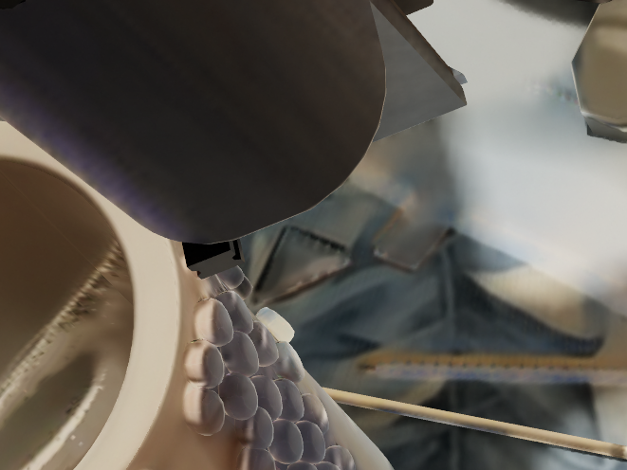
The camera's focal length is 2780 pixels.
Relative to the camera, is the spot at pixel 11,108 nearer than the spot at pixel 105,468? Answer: yes
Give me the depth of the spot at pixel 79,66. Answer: 0.343m
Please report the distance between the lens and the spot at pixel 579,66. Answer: 0.651m
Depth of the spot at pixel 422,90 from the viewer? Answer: 0.493m
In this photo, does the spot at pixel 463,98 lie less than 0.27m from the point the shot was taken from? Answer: no
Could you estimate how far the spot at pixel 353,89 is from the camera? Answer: 0.381m
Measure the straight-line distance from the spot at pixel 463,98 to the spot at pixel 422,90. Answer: 0.012m
